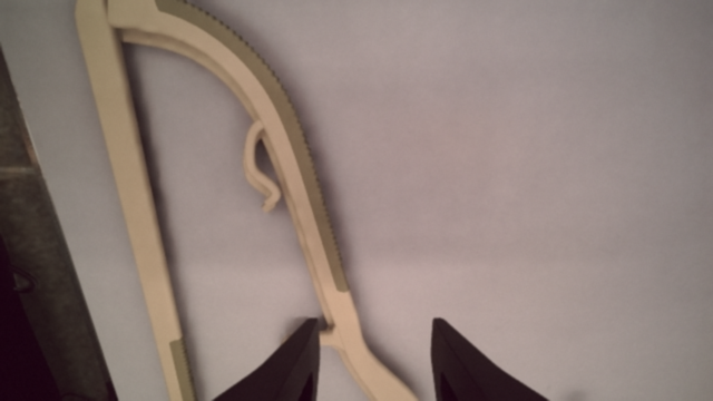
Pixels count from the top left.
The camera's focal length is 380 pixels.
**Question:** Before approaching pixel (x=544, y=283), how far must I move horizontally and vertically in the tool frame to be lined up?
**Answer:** Right 2.9 inches and down 0.5 inches

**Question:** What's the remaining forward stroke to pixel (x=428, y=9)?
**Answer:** 1.9 inches

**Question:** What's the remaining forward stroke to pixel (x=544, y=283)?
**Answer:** 1.9 inches

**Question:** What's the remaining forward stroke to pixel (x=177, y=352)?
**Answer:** 1.5 inches

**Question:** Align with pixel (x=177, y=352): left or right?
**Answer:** Left

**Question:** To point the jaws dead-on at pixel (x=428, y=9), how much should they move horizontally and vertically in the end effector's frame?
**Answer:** Right 0.7 inches and up 3.6 inches

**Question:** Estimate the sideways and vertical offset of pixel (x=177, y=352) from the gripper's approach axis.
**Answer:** Left 3.4 inches and down 1.8 inches

